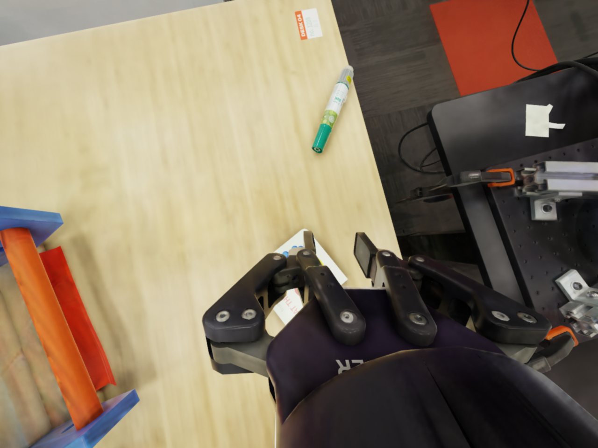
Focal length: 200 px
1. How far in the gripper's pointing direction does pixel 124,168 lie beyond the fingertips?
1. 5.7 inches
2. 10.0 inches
1. 5.7 inches
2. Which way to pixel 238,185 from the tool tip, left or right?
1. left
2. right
1. left
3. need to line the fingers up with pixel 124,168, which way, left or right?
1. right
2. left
2. left
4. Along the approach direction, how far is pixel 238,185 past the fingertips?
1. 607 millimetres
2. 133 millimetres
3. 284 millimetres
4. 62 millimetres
2. 133 millimetres
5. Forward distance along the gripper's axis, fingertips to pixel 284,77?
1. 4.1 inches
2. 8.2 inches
2. 8.2 inches
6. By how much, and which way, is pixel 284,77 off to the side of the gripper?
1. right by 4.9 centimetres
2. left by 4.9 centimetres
2. left by 4.9 centimetres
